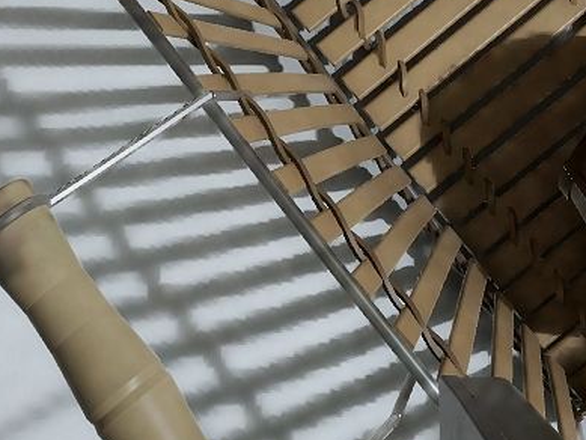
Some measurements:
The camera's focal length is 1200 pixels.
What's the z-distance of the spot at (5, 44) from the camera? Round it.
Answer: about 40cm
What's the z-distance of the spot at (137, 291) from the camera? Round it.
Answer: about 39cm
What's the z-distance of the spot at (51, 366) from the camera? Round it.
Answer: about 39cm
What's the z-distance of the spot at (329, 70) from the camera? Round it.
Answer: about 40cm
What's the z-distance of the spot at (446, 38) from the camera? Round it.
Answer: about 40cm
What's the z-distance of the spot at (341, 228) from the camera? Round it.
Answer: about 31cm
